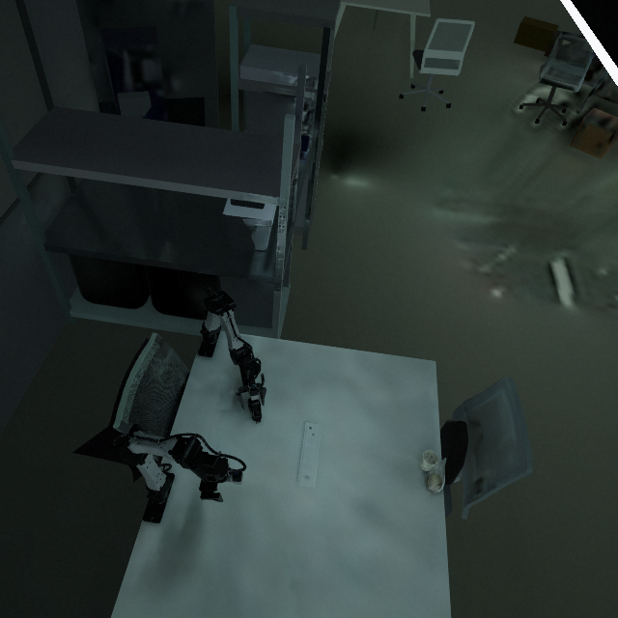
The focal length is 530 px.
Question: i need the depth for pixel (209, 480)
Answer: approximately 170 cm

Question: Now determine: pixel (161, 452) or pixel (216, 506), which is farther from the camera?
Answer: pixel (216, 506)

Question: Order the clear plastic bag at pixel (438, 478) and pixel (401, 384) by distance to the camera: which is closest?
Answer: the clear plastic bag at pixel (438, 478)

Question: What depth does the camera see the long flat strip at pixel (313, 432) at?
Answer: approximately 234 cm

